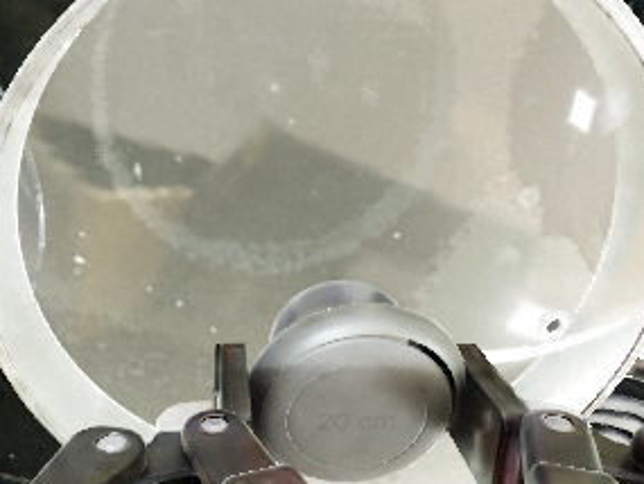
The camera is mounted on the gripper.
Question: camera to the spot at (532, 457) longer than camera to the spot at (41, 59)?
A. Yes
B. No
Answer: B

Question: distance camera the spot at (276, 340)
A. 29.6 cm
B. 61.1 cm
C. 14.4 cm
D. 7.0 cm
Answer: C

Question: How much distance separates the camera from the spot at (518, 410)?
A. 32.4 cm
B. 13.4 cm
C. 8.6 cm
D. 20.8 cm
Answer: B

